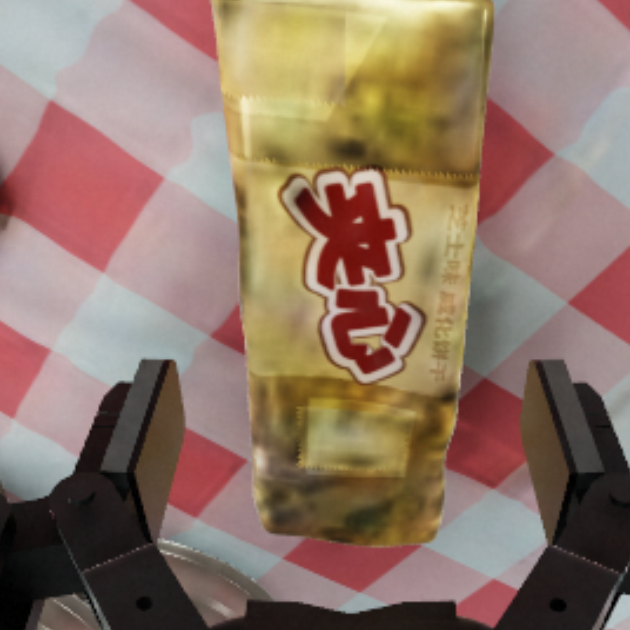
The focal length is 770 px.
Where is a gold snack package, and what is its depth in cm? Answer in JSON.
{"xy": [393, 50], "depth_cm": 15.4}
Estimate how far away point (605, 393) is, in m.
0.26
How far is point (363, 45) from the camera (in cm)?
15.4
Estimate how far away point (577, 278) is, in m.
0.23
